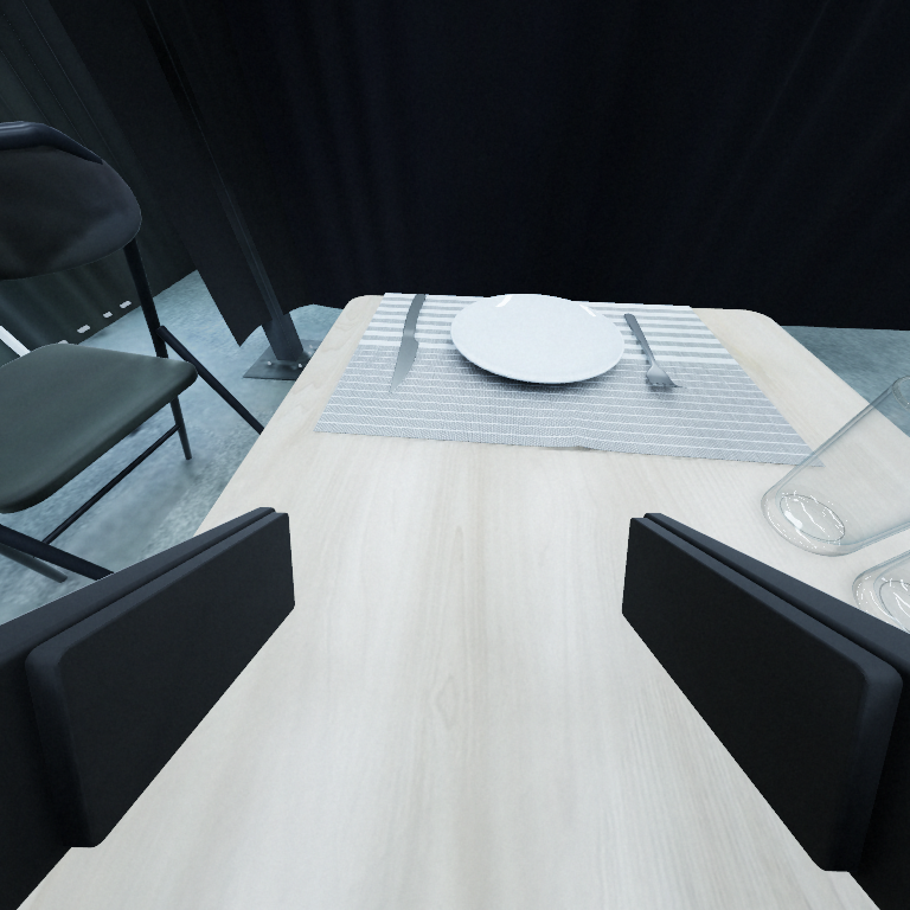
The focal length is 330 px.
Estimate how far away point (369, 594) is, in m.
0.211
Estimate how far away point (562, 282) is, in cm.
120.5
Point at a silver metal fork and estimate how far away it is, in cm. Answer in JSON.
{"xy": [659, 375], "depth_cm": 36.0}
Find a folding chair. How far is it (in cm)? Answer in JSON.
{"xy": [68, 200], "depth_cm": 39.7}
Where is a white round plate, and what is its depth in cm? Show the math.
Pixel: (529, 339)
Opposite edges: (450, 332), (624, 344)
Span in the image = √((624 − 450)² + (344 − 332)²) = 174 px
Physical span ≈ 20.1 cm
Depth = focal length × physical span / span in the image = 330 × 20.1 / 174 = 38.1 cm
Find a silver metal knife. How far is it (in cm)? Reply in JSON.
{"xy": [408, 337], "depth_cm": 40.9}
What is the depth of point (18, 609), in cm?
76.5
